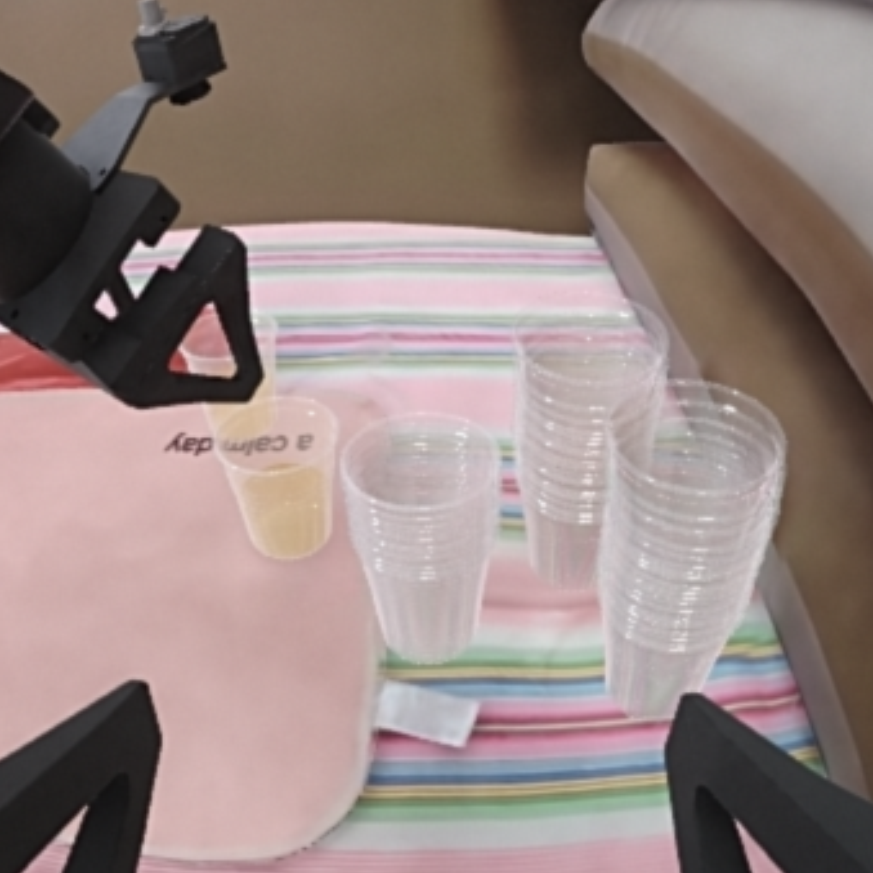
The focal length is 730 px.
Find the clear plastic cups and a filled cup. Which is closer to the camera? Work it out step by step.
Clear plastic cups: pixel (384, 506), depth ≈ 27.6 cm
Filled cup: pixel (284, 485), depth ≈ 35.7 cm
Compare the depths: 27.6 < 35.7
Closer to the camera: clear plastic cups
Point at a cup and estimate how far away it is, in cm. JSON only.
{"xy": [750, 426], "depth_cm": 25.5}
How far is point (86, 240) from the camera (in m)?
0.216
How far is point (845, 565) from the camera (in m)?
0.274
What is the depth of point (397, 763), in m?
0.303
